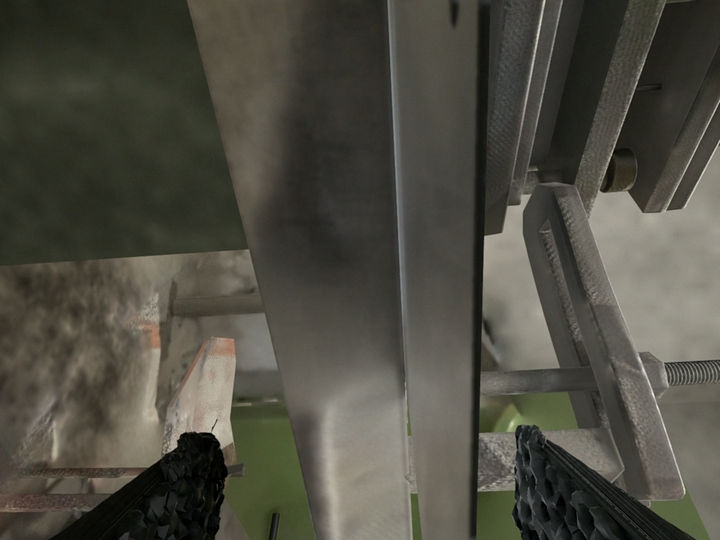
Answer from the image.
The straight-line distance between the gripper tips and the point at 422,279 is 3.8 centimeters.
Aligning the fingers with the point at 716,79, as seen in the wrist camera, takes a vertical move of 6.7 centimeters up.
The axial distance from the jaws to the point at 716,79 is 30.2 centimeters.
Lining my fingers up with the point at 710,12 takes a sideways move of 25.4 centimeters to the right.
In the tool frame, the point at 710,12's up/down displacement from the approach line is 11.2 centimeters up.
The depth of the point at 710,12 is 33.1 centimeters.
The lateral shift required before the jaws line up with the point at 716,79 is 26.7 centimeters to the right.
